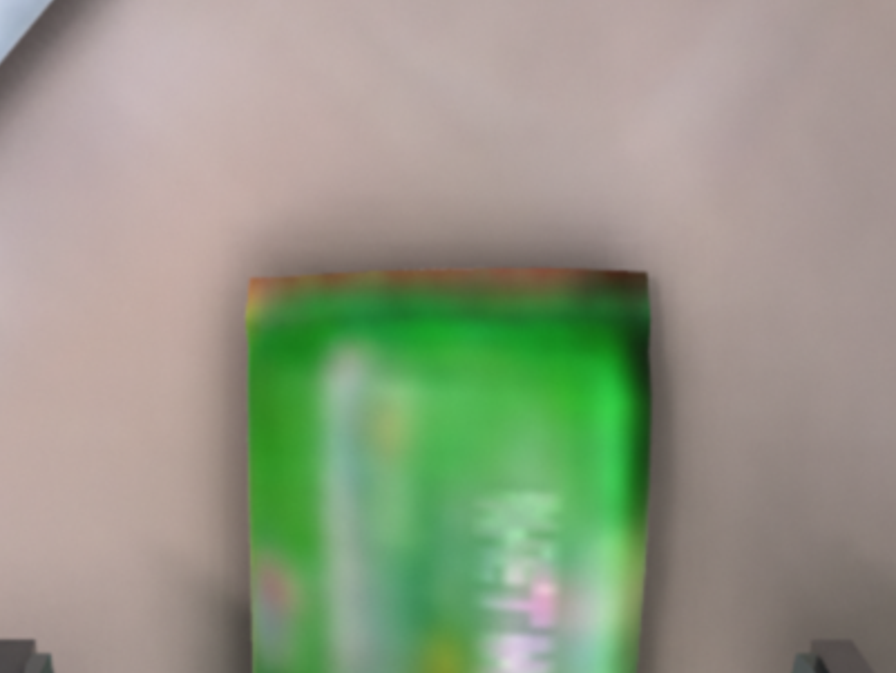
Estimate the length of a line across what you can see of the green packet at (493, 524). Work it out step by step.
Actual size ≈ 5.1 cm
Edges: (250, 524), (647, 524)
Apparent size = 647 − 250 = 397 px
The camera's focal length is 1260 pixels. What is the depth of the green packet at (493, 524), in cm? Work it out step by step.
Distance = focal length × actual size / apparent size = 1260 × 5.1 / 397 = 16.2 cm
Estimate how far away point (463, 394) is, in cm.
15.5
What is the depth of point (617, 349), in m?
0.159
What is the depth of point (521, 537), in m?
0.158
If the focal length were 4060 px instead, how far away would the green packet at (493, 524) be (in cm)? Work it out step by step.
Distance = focal length × actual size / apparent size = 4060 × 5.1 / 397 = 52.2 cm
